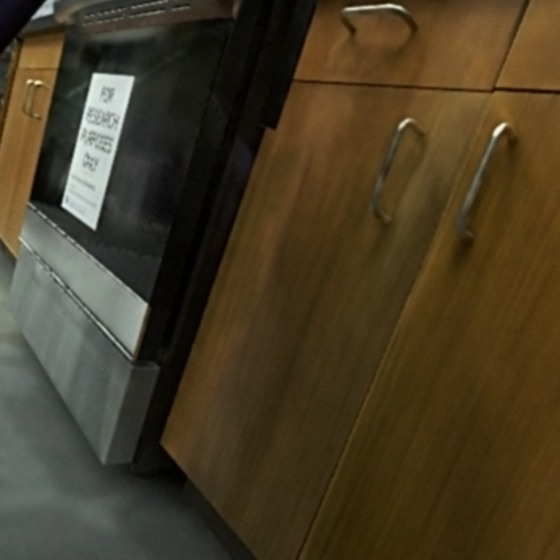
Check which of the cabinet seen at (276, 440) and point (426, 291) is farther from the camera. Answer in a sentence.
I think the cabinet seen at (276, 440).
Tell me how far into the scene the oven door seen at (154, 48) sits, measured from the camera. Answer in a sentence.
It's roughly 79.9 cm from the lens.
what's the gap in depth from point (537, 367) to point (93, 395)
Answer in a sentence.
The gap is 44.9 cm.
